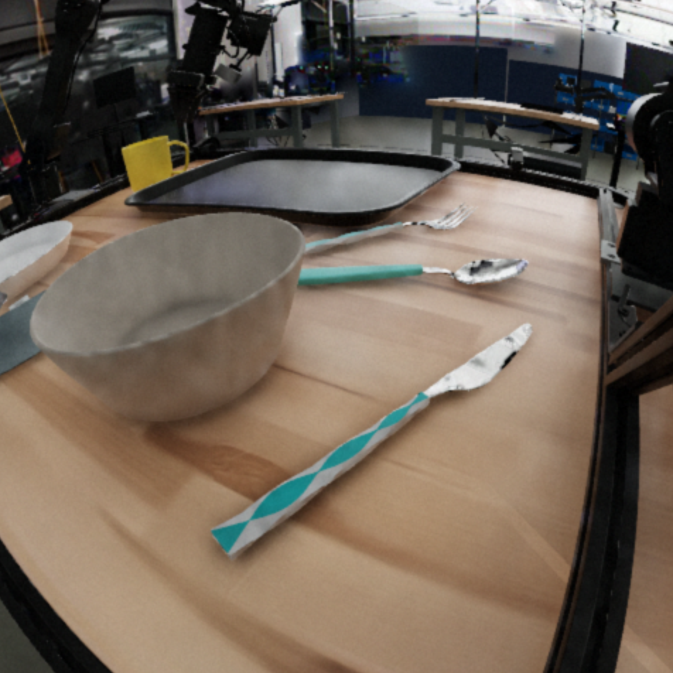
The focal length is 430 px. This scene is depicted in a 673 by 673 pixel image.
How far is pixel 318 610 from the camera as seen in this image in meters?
0.13

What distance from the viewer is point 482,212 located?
0.47 metres

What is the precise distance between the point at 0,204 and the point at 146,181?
1197 millimetres

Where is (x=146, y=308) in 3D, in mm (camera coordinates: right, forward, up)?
(-142, 297, 23)

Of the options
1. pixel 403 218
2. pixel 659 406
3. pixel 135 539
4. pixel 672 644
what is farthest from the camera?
pixel 403 218

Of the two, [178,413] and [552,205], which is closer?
[178,413]

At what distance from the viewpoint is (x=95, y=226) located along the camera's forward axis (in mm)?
569

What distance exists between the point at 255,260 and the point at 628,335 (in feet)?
0.77

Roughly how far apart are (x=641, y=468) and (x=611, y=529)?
0.06m

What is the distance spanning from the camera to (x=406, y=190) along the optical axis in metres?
0.54

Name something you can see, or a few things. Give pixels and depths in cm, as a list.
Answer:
- fork (348,238): 38.6 cm
- yellow mug (146,171): 65.9 cm
- beige bowl (170,280): 30.4 cm
- black tray (315,201): 51.3 cm
- knife (482,366): 23.3 cm
- spoon (489,269): 32.7 cm

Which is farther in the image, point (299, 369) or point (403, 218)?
point (403, 218)

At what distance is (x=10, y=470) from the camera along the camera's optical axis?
193 mm

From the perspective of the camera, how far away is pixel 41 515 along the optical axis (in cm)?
16.8

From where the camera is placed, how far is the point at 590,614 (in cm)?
9.9

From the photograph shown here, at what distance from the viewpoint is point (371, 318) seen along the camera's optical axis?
0.29 meters

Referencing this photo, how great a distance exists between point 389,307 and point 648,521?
0.21 metres

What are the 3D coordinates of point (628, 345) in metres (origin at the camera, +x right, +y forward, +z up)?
(0.128, 0.157, -0.001)
